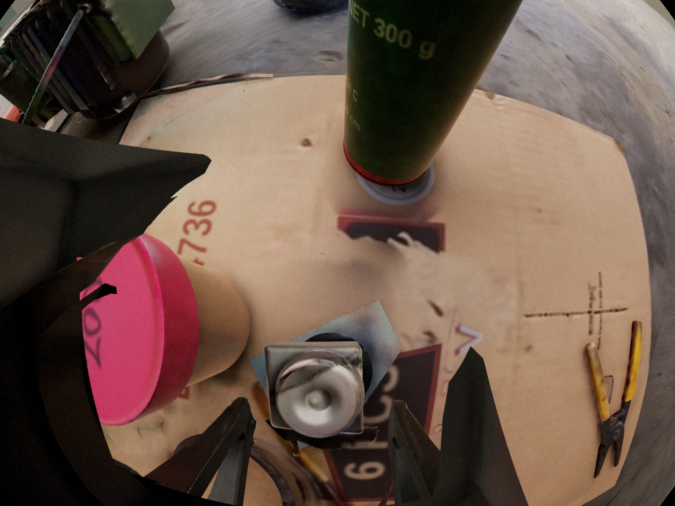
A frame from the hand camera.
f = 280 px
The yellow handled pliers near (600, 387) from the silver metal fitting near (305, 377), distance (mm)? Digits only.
232
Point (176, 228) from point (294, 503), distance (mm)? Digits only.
205
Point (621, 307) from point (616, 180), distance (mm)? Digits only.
135
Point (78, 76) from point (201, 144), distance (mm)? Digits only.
150
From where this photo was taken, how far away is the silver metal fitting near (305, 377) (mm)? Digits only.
100
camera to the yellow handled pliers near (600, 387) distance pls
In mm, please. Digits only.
136
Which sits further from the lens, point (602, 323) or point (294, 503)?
point (602, 323)
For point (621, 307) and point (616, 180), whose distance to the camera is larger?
point (616, 180)
